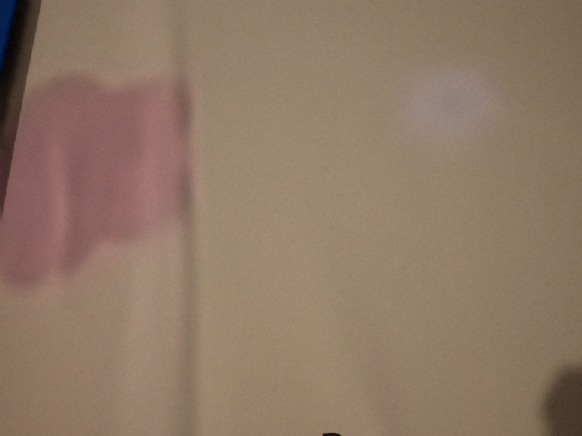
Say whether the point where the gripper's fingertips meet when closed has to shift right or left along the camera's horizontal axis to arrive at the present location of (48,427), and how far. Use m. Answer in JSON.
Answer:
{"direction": "left", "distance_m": 0.082}

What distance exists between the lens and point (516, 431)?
8.37 inches

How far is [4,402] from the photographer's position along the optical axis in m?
0.22

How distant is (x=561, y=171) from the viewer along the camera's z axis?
0.26 meters

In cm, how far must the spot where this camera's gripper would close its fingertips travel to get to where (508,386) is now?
13.0

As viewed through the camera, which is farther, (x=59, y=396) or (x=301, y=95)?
(x=301, y=95)

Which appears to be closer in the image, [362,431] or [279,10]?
[362,431]

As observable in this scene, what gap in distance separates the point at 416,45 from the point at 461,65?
22 mm

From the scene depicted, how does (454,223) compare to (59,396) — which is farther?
(454,223)

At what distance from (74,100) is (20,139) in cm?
2.8

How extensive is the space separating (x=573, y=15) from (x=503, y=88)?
0.06 m

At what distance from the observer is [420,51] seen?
290 millimetres

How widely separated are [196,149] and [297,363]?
9.7 centimetres

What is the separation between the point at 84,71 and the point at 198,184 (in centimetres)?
7.9

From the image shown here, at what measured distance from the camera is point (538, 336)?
0.23 metres

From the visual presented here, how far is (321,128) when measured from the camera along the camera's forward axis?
272mm

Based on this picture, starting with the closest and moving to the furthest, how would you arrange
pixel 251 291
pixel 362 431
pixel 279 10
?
1. pixel 362 431
2. pixel 251 291
3. pixel 279 10

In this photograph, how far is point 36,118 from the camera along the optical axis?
278 mm

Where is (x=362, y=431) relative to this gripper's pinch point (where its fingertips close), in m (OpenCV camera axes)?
(0.020, 0.027, 0.104)

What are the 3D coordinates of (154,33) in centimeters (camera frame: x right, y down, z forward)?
(-6.2, -8.3, 29.9)

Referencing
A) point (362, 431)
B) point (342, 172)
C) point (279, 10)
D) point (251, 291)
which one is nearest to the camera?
point (362, 431)

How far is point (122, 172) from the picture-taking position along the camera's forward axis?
0.26 meters

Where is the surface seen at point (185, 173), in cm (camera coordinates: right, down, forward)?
(-4.2, -1.8, 26.3)

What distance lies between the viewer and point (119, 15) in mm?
305

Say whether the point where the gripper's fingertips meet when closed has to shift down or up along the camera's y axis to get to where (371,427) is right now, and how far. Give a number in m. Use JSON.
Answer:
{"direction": "down", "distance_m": 0.026}

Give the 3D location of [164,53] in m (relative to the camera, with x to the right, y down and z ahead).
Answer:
(-0.056, -0.073, 0.293)
